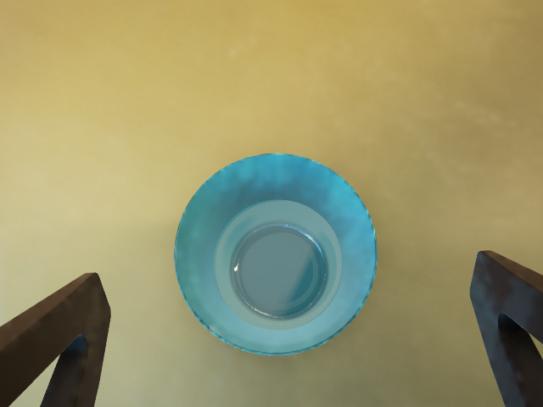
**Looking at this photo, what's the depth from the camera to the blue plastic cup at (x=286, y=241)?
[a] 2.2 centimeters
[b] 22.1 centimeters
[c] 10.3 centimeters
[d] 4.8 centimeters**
[b]

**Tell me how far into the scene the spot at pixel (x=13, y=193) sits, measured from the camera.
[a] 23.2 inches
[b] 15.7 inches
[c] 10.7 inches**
[c]

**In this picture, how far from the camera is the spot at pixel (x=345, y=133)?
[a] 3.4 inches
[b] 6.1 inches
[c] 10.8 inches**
[c]

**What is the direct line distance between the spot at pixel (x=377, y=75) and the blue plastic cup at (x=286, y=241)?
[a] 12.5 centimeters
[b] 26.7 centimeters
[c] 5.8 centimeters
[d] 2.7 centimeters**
[a]

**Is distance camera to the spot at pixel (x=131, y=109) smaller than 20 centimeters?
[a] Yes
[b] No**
[b]

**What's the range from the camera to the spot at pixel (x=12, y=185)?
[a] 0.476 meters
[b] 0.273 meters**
[b]

